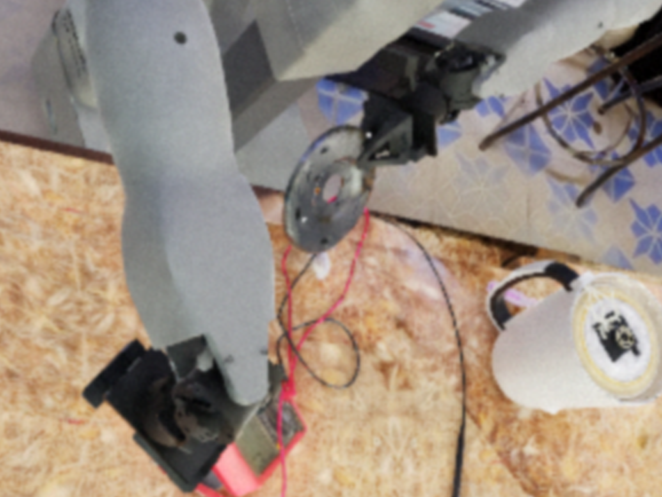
The white kettle located at [619, 340] lies at roughly 1373 millimeters from the camera.
The camera depth at the surface at [122, 5] is 839 millimeters.
The range from the camera to the surface at [195, 395] is 812 millimeters.
